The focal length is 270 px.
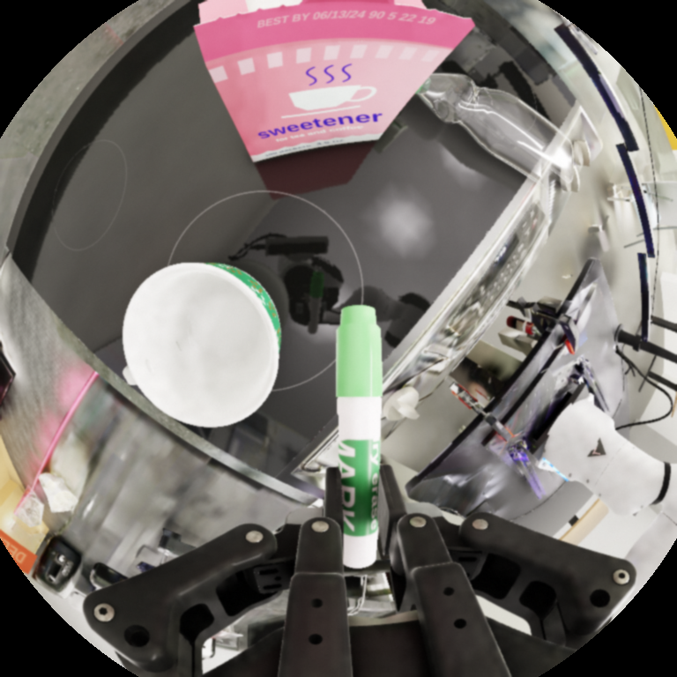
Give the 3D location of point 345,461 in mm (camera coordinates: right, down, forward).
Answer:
(3, 49, 101)

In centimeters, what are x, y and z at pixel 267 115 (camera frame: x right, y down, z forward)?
(-4.7, -14.7, 13.2)

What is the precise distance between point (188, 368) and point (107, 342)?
129 millimetres

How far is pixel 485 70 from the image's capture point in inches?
7.56

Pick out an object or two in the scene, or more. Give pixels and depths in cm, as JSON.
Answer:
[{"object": "clear bottle", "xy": [525, 133], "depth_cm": 17.6}]

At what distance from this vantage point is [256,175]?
0.215 meters

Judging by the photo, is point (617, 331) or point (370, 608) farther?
point (370, 608)

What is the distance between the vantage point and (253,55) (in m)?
0.069

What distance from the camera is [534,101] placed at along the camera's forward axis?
20.9 cm

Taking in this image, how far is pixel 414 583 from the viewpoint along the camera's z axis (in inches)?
1.58

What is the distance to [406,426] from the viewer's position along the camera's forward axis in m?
1.454

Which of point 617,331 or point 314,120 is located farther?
point 617,331

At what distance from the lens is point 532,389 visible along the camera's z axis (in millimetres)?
379

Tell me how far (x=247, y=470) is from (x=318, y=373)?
17.4 centimetres

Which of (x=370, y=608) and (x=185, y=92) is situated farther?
(x=370, y=608)

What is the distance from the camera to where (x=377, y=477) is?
0.101 meters

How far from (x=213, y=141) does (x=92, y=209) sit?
162 mm

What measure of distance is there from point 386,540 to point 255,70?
20.7cm
